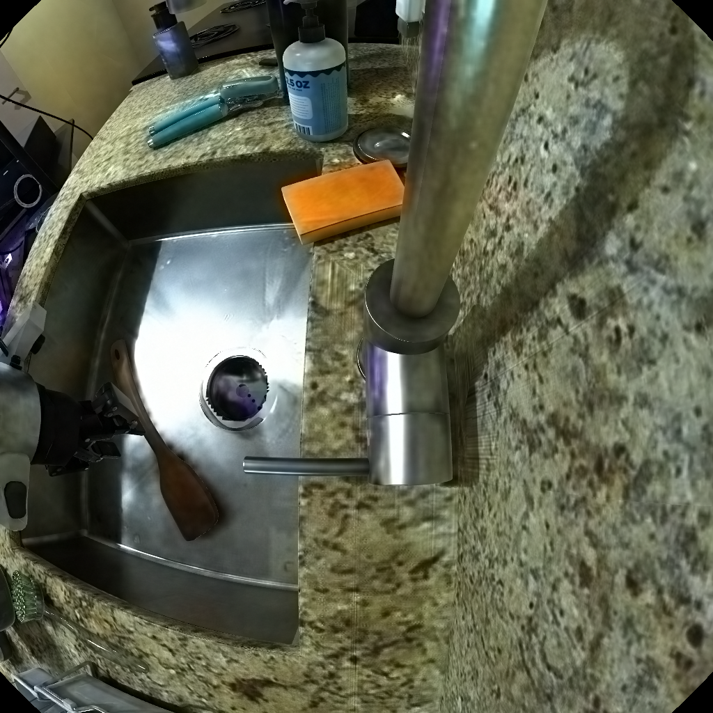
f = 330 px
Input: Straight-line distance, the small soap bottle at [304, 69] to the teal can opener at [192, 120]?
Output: 8.5 in
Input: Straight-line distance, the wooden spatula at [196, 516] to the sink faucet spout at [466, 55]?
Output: 18.2 in
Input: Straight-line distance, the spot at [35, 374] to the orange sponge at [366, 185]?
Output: 19.1 in
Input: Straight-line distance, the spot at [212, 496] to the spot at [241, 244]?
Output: 14.7 in
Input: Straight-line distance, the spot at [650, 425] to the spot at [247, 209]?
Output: 20.1 in
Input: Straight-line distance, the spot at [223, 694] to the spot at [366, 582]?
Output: 7.8 in
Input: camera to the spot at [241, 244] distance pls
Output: 18.8 in
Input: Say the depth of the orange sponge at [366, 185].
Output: 11.5 in
